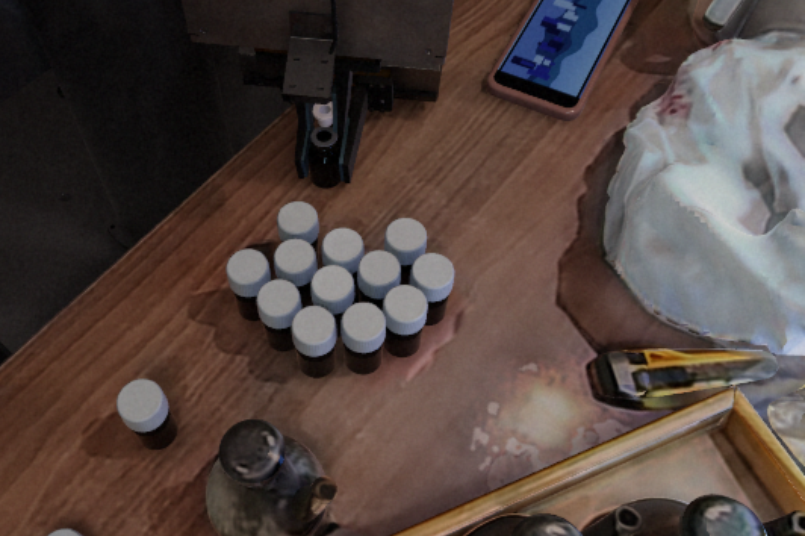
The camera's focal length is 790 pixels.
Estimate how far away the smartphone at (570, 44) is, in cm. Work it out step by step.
True size ≈ 8.0 cm
Endpoints: (522, 19), (606, 62)
Apparent size = √((606 − 522)² + (62 − 19)²) = 94 px
Depth = focal length × true size ÷ apparent size = 790 × 8.0 ÷ 94 = 67.2 cm
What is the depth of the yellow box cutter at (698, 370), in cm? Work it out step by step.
True size ≈ 11.4 cm
Endpoints: (588, 376), (777, 366)
Apparent size = √((777 − 588)² + (376 − 366)²) = 189 px
Depth = focal length × true size ÷ apparent size = 790 × 11.4 ÷ 189 = 47.7 cm
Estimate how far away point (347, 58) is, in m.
0.472
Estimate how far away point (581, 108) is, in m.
0.611
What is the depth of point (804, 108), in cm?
56.6
